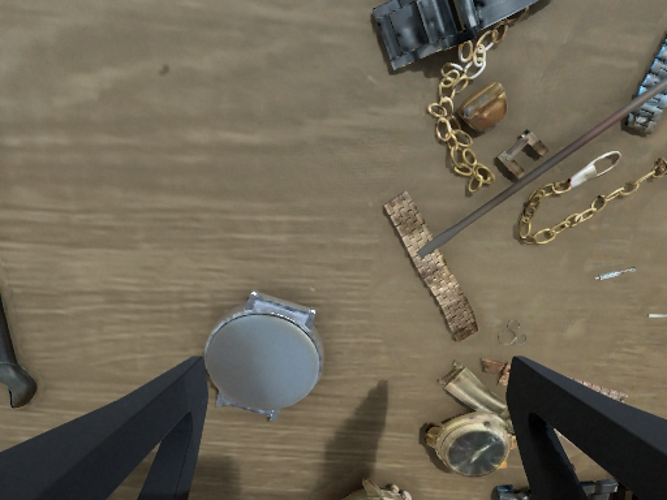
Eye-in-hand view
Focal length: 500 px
Prompt: What depth would a depth sensor at the camera report for point (330, 22), in millimeters?
Response: 160 mm

Prompt: Which is nearer to the camera, would you say: the short gold chain @ (463, 70) or the silver round watch case @ (274, 362)?
Response: The short gold chain

Prompt: Check: the small gold watch @ (490, 440) nearer than 400 mm to camera? Write 1 for yes and 0 for no.
Response: 1

Prompt: Which is the closer of the two, point (197, 343) or point (520, 30)?
Response: Point (520, 30)

Prompt: What distance is there between the small gold watch @ (490, 440) and the silver round watch case @ (274, 362), in millimeters?
Response: 97 mm

